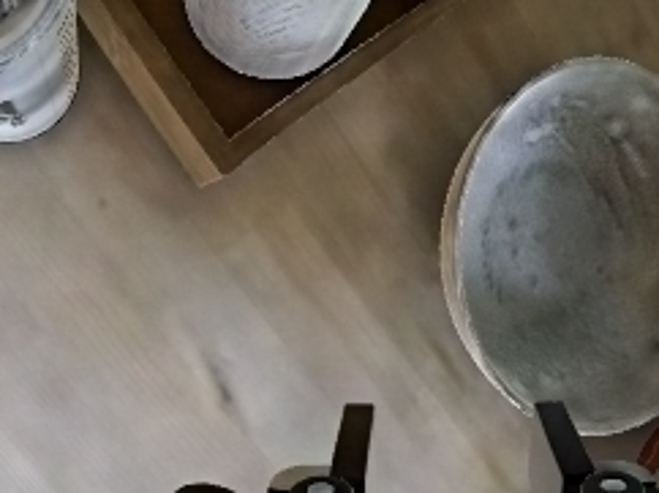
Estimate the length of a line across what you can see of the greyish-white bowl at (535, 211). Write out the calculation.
True span ≈ 14.3 cm
Edge pixels: (590, 57), (590, 435)
Apparent span = 435 − 57 = 378 px
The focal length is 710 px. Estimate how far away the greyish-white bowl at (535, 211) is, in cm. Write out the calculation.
Distance = focal length × true span / apparent span = 710 × 14.3 / 378 = 26.9 cm
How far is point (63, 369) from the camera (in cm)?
21.5
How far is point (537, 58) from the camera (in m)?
0.31
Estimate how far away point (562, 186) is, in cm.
30.1
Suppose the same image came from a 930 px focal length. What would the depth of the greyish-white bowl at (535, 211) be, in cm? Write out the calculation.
Distance = focal length × true span / apparent span = 930 × 14.3 / 378 = 35.2 cm
